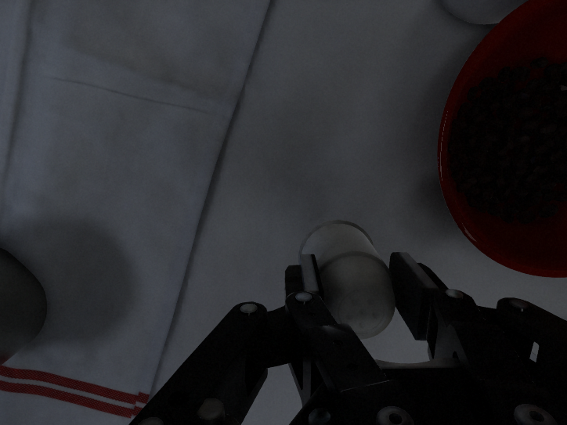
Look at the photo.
Say how far the tool tip is from the red bowl near [519, 243]. Use inches.
approximately 5.7 inches
Say how far the tool tip is from the beans near [559, 175]. Use inches.
approximately 7.5 inches
